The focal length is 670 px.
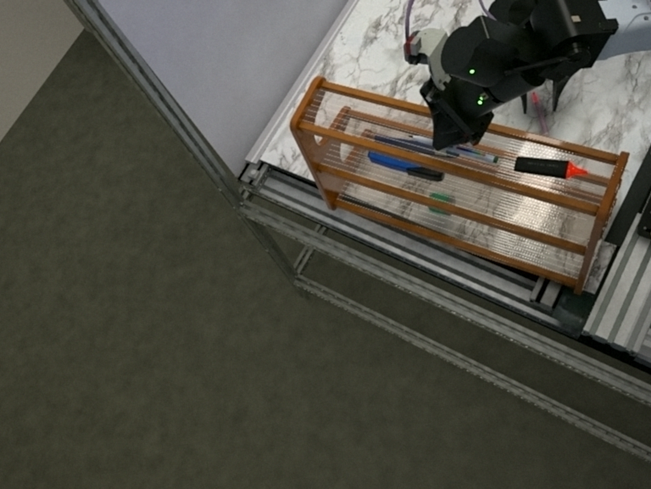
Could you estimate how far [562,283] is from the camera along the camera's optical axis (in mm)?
1193

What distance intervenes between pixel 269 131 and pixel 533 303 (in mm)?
657

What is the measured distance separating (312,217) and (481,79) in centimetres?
67.4

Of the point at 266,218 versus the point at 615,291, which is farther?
the point at 266,218

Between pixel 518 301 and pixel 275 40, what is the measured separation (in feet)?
2.323

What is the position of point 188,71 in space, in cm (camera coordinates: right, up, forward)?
(-24.3, 30.6, 117.3)

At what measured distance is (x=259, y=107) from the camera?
4.655 ft

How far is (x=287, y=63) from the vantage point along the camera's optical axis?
144.7 centimetres

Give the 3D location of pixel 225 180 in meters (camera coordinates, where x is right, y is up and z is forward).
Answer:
(-0.216, 0.138, 1.433)

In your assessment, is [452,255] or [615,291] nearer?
[615,291]

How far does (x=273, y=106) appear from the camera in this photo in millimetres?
1465

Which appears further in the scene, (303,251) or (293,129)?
(303,251)

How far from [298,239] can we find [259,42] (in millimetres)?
428

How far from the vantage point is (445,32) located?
0.887 m

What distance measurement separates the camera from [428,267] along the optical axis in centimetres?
130.1

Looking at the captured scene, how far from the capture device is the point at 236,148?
4.605ft

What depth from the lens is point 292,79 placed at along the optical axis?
148.8cm

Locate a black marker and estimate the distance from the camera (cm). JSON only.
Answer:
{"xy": [550, 171], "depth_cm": 93.6}
